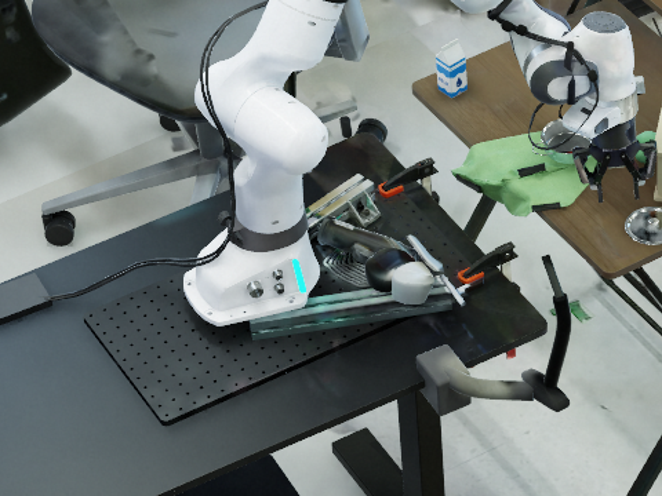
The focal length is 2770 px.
1. Is pixel <301, 376> in excess of 2 m from the lens?
yes
2. State how much farther from the camera pixel <145, 55> is than pixel <619, 259>. Use a full sentence.
Along the optical axis, pixel <145, 55> lies beyond pixel <619, 259> by 0.82 m.
3. please estimate depth for the green cloth at <509, 161>
Use a full sentence.
In this image, the depth of the green cloth at <509, 161> is roughly 4.82 m.
4. does the camera sit more than 3 m from the blue white milk carton at <451, 76>
yes
5. what is distance of pixel <586, 21> to the camera
Use a full sentence.
The camera is separated from pixel <586, 21> by 4.44 m.
6. Estimate, in the real 3D scene, the distance from pixel <619, 259> to the blue white milk carton at <451, 76>. Use a full sentence.
As the crow flies, pixel <619, 259> to the blue white milk carton at <451, 76> is 0.53 m.
